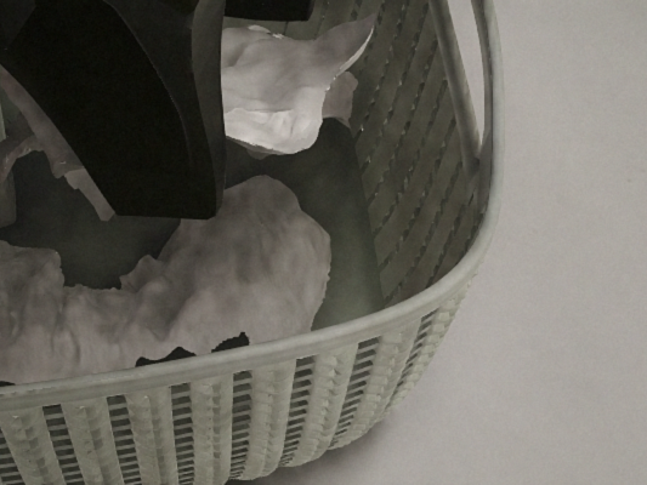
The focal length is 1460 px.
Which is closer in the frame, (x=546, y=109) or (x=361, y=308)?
(x=361, y=308)

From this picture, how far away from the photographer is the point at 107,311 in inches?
13.22

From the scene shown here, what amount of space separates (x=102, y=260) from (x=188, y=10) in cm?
16.9

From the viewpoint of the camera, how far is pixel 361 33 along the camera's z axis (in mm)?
276

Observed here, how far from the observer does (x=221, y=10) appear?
0.228 m

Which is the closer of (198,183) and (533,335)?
(198,183)

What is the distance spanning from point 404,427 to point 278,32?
113 mm

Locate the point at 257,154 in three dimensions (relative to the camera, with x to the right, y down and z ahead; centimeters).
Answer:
(-1.7, -2.2, 37.2)

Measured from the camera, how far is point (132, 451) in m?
0.281

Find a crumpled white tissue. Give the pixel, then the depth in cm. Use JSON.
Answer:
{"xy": [285, 93], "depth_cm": 26.5}

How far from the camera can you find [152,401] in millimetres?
260

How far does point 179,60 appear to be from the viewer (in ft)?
0.718

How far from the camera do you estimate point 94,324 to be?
1.093 feet

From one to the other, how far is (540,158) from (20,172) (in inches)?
5.36

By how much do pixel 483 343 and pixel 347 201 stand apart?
0.168ft

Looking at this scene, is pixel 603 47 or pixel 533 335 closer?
pixel 533 335

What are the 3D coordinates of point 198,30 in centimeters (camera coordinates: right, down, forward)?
(-1.8, -3.1, 21.6)

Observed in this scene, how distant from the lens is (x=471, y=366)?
357mm
